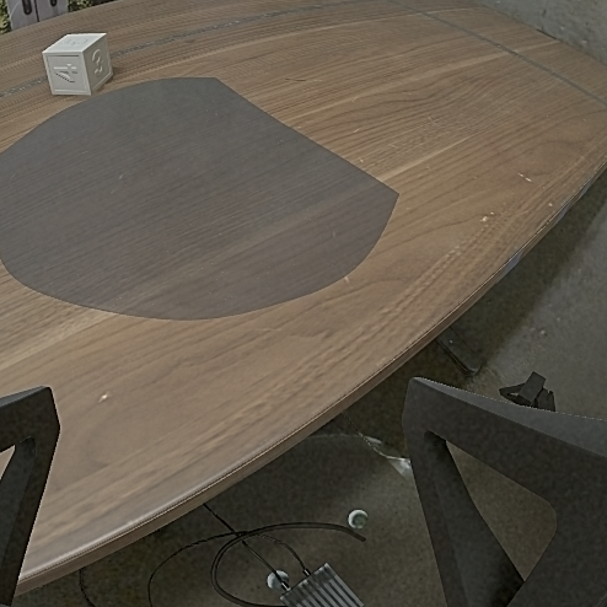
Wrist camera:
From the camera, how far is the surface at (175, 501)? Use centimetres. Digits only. 18.2
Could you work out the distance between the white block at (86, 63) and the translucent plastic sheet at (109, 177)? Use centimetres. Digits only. 16.0
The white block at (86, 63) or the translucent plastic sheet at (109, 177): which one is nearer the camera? translucent plastic sheet
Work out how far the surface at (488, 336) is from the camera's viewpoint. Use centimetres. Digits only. 120.0
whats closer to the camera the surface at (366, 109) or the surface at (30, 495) surface at (30, 495)
